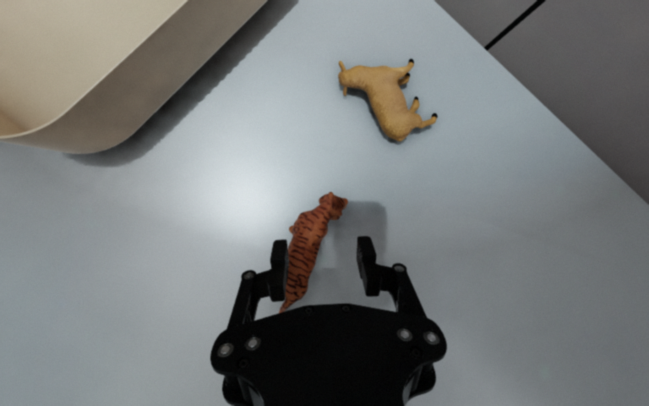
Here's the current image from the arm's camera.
Tell me how far into the scene the tan animal toy at 385,112 sits, measured from the camera. (Unit: cm)
24.0

Which way must you shift to be aligned with the orange tiger toy at 297,282: left or right?
left

Where do I need to move, side to side and up and down, to be pointing at the tan animal toy at 385,112? (Unit: cm) Positive means right and down.
+6.0, -6.0

How far is the spot at 537,104 from where the fingertips are? (Unit: cm)
28.8

